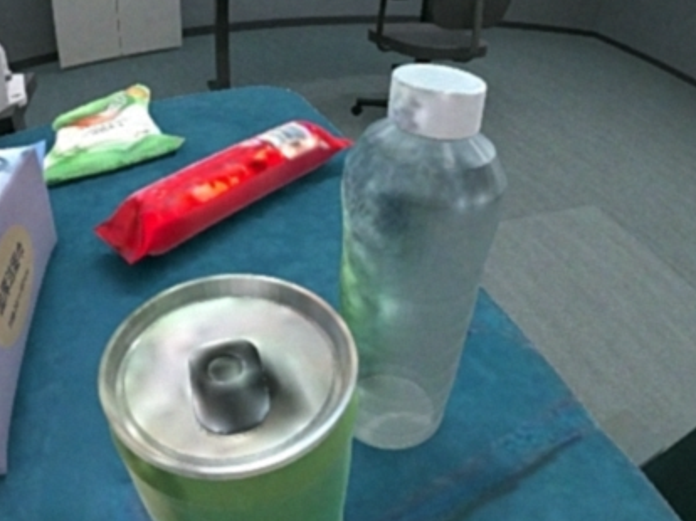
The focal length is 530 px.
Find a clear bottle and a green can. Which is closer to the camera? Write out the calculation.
Clear bottle: at (416, 251), depth: about 17.2 cm
Green can: at (268, 473), depth: about 9.1 cm
Comparison: 9.1 < 17.2
Closer: green can
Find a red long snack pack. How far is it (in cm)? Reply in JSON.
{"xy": [187, 212], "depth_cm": 34.1}
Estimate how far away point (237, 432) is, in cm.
9.4
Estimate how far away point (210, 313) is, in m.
0.12
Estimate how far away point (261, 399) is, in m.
0.10
